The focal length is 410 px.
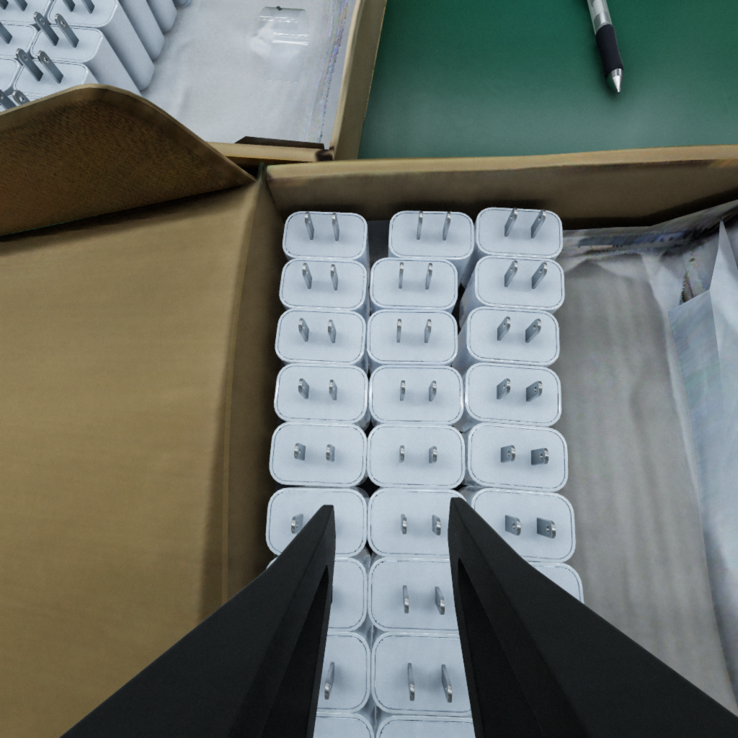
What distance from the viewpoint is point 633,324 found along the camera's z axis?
23.2 cm

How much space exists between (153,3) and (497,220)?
289 millimetres

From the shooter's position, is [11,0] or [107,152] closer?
[107,152]

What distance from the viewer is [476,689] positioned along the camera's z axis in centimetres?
8.2

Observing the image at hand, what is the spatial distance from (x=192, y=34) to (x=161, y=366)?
27.5cm

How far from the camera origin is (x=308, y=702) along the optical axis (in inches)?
3.26

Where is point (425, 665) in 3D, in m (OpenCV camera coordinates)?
(0.021, 0.112, 0.155)

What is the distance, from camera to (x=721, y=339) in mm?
202

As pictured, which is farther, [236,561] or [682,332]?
[682,332]

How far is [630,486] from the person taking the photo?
21.0 cm

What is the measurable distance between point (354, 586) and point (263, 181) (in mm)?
184

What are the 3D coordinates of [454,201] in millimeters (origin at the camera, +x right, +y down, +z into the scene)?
(44, -86, 211)

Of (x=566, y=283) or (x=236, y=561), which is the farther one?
(x=566, y=283)

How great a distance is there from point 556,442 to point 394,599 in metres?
0.09

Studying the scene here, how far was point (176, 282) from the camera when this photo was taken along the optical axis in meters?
0.19

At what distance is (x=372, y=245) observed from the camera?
24.1 centimetres

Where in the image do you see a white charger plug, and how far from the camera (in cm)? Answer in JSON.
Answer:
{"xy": [327, 452], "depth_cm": 16.2}

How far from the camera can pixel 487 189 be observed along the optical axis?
0.20 metres
